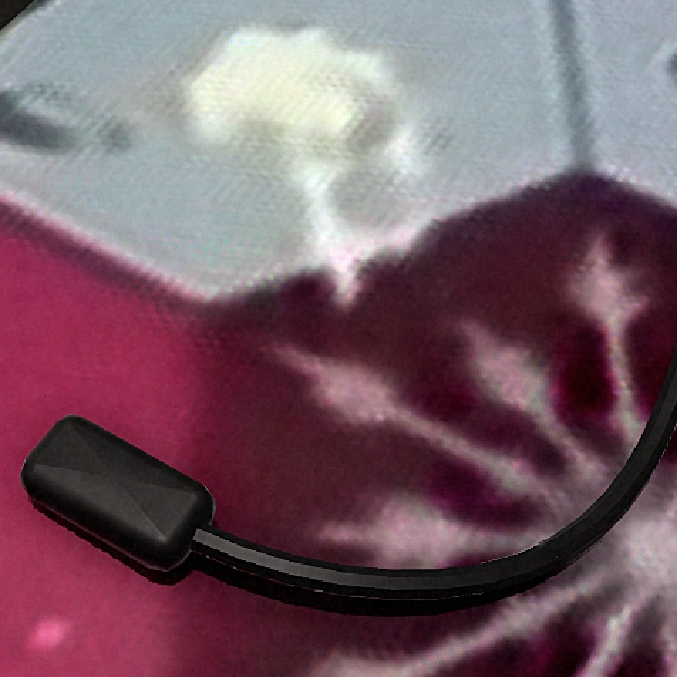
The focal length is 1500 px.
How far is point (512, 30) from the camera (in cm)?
20.2
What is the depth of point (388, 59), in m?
0.20
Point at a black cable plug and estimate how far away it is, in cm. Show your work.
Position in the image: (152, 495)
Endpoints: (37, 444), (193, 536)
Span in the image = sqrt((193 - 37)**2 + (536 - 444)**2) = 181 px
True span ~ 1.9 cm
Distance = focal length * true span / span in the image = 1500 * 1.9 / 181 = 15.7 cm
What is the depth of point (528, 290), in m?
0.18
